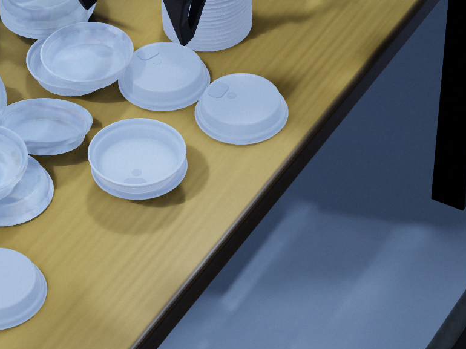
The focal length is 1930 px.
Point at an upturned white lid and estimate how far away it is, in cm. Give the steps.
Pixel: (127, 155)
Opposite edges: (87, 155), (185, 155)
Size in pixels = 185 - 87 = 98 px
Actual size: about 8.4 cm
Distance from the camera = focal length * actual size / size in pixels = 1930 * 8.4 / 98 = 165.4 cm
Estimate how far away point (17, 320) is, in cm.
156.7
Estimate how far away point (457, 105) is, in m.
2.56
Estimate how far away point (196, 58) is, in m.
1.77
